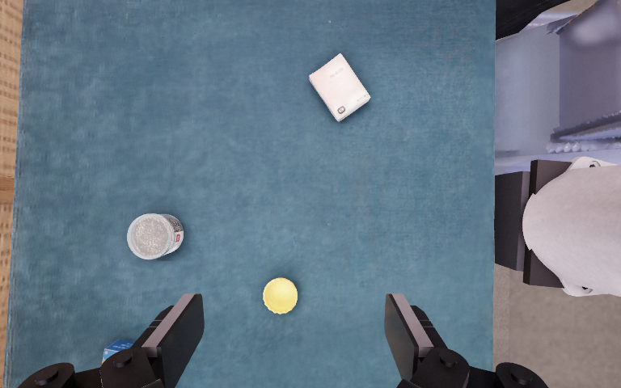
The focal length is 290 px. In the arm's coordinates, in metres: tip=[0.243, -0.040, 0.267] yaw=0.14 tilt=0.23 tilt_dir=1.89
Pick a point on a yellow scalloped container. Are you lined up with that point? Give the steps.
Yellow scalloped container: pixel (283, 299)
Going straight down, the gripper lands at: (312, 237)
Gap right in the image ≈ -0.041 m
Gap up in the image ≈ -0.087 m
Image right, in the arm's axes = (cos(yaw), sin(yaw)) = (cos(0.14), sin(0.14)) = (0.990, 0.140)
Image up, in the arm's axes = (-sin(yaw), cos(yaw)) = (-0.140, 0.990)
Move = gap right × image right + gap up × image up = -0.041 × (0.990, 0.140) + (-0.087) × (-0.140, 0.990) = (-0.028, -0.092) m
Target = tip + move = (0.243, -0.040) + (-0.028, -0.092) = (0.215, -0.132) m
Length of the move = √((-0.028)² + (-0.092)²) = 0.096 m
Lined up (within 0.02 m)? 0.096 ≥ 0.02, so no
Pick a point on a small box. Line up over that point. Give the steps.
Small box: pixel (351, 95)
Going straight down, the gripper lands at: (312, 237)
Gap right in the image ≈ 0.053 m
Gap up in the image ≈ 0.195 m
Image right, in the arm's axes = (cos(yaw), sin(yaw)) = (cos(0.14), sin(0.14)) = (0.990, 0.140)
Image up, in the arm's axes = (-sin(yaw), cos(yaw)) = (-0.140, 0.990)
Move = gap right × image right + gap up × image up = 0.053 × (0.990, 0.140) + 0.195 × (-0.140, 0.990) = (0.025, 0.200) m
Target = tip + move = (0.243, -0.040) + (0.025, 0.200) = (0.268, 0.160) m
Length of the move = √(0.025² + 0.200²) = 0.202 m
Lined up before the move (within 0.02 m)? 0.202 ≥ 0.02, so no
